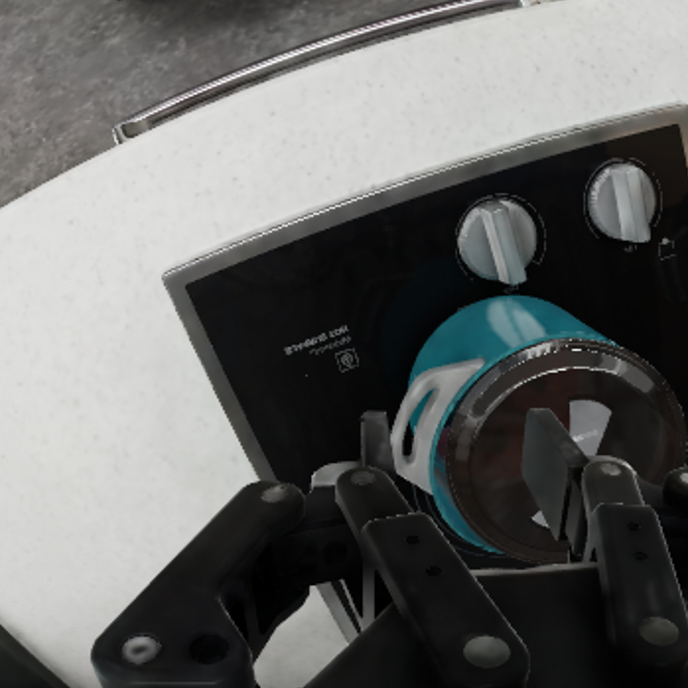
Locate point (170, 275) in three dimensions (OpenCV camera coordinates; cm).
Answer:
(-8.7, -3.5, 29.5)

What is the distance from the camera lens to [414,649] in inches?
3.08

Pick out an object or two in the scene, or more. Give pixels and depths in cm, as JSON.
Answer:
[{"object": "turquoise pot", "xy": [481, 334], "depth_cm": 26.2}, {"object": "stove knob", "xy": [507, 245], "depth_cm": 28.2}, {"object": "silver metal bar", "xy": [200, 93], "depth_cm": 53.1}]

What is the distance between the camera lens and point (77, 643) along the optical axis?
0.378 meters

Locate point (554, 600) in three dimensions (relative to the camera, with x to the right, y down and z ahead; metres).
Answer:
(0.034, 0.041, 0.087)

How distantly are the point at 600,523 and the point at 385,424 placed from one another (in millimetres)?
69

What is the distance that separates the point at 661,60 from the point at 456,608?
322 mm

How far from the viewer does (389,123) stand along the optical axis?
0.931 feet

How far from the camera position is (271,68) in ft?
1.737

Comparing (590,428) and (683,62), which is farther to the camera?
(683,62)

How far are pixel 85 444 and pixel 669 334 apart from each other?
0.352 m

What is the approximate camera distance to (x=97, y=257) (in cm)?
29.2

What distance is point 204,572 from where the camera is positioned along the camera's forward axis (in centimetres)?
9.3

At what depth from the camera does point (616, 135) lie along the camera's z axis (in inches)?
11.33

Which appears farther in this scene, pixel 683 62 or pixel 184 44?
pixel 184 44

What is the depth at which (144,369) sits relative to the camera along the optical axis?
31.5 centimetres

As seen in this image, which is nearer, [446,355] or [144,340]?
[446,355]

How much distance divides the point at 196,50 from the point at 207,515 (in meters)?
0.971
